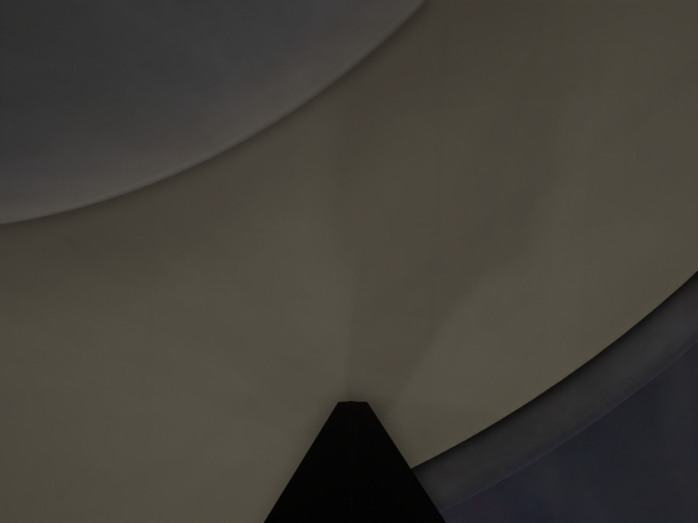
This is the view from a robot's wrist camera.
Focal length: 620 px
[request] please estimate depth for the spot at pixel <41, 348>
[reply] It's about 7.8cm away.
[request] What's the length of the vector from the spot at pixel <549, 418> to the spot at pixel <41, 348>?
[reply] Just about 6.5cm.
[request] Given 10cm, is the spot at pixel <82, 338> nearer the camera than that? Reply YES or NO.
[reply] YES
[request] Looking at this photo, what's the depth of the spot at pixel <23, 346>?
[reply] 7.8cm.
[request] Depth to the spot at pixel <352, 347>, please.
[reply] Depth: 7.5cm.
